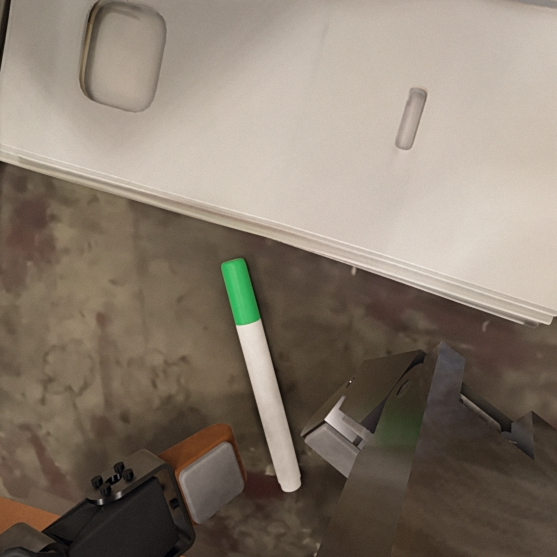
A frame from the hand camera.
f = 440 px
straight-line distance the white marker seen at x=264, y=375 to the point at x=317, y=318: 4.0cm
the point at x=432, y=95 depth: 17.4cm
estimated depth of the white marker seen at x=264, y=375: 22.1cm
